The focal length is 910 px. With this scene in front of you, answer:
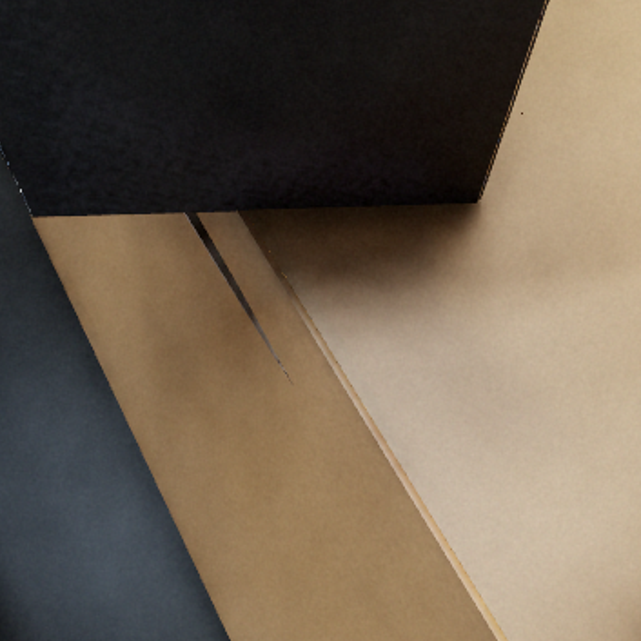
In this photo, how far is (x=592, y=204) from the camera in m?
0.193

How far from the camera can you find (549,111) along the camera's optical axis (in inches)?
8.01

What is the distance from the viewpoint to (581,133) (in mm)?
201

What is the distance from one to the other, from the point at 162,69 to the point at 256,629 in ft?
0.459

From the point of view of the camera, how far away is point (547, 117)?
0.203m

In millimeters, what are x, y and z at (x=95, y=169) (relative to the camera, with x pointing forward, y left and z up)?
(174, 44, 29)

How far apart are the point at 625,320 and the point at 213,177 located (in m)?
0.085

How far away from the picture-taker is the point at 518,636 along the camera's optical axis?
153mm

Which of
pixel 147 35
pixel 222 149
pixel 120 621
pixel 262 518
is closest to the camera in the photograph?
pixel 147 35

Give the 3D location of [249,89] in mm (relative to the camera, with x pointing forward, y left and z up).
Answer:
(156, 12, 40)

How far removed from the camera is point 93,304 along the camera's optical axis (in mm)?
266

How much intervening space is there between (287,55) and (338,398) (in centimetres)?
6.5

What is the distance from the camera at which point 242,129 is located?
0.543ft

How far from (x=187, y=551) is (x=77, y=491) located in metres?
0.038

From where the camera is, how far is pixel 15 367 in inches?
11.06

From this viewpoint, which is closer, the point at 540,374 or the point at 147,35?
the point at 147,35

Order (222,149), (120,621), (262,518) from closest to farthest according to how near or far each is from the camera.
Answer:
(222,149) → (262,518) → (120,621)

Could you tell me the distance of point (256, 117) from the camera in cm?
16.2

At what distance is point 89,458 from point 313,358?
0.386 ft

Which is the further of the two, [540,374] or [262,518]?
[262,518]

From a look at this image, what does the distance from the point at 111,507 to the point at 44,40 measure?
0.157m

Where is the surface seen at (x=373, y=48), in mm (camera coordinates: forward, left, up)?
(148, -8, 44)
